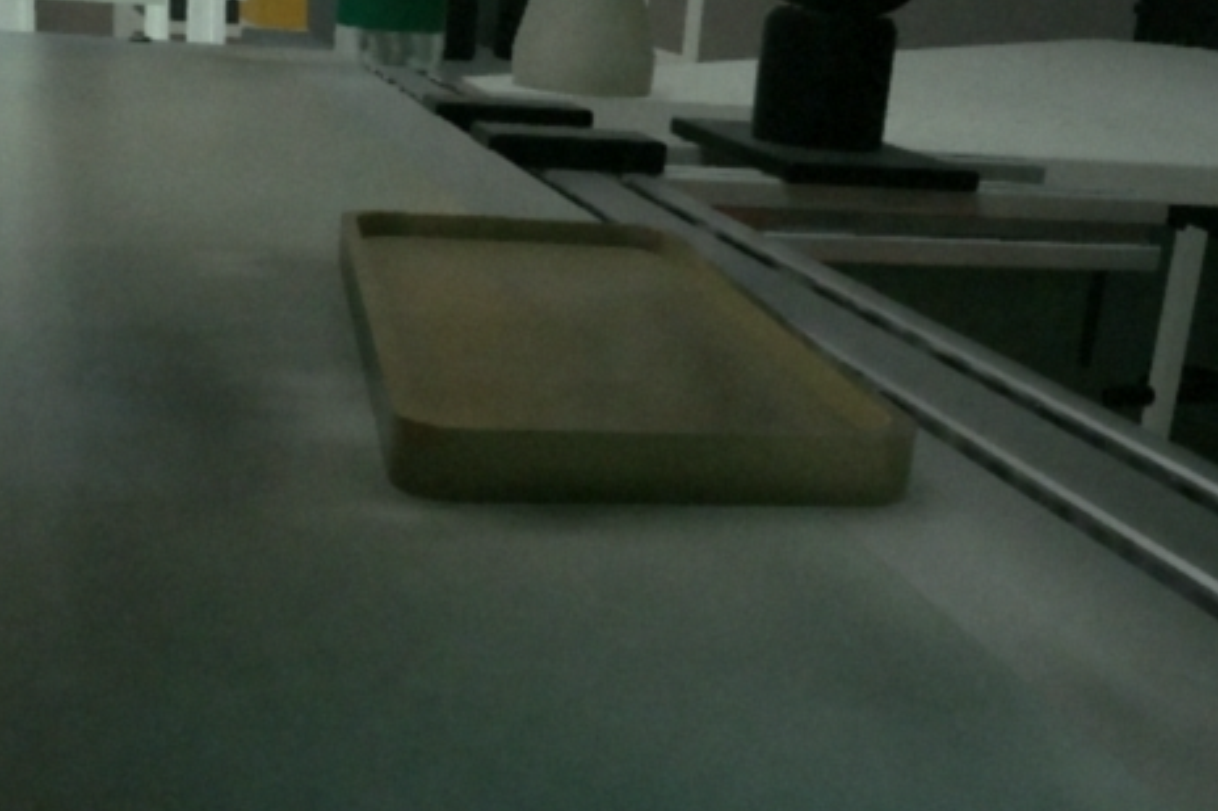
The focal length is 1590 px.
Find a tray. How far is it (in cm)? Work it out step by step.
Pixel: (552, 332)
Edge pixels: (360, 356), (839, 361)
Span in pixels = √((839 − 360)² + (361 − 356)²) = 479 px
Real span ≈ 7.8 cm
Distance from the camera = focal length × real span / span in pixels = 1590 × 7.8 / 479 = 25.9 cm
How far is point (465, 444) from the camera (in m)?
0.21
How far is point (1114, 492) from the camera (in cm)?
26.1
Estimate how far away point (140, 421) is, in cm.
23.4
